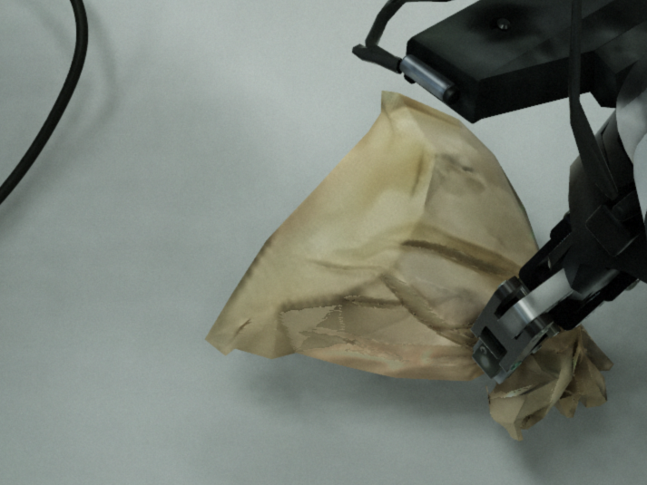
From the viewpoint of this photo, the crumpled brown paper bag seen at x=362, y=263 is seventy-one centimetres away.
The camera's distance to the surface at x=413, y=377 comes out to seventy-five centimetres.
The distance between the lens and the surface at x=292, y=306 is seventy-two centimetres.
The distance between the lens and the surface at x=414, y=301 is seventy-one centimetres.
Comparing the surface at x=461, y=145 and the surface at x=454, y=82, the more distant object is the surface at x=461, y=145.
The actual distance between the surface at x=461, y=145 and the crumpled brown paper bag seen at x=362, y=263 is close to eight centimetres.
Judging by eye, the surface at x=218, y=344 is seventy-five centimetres from the camera.
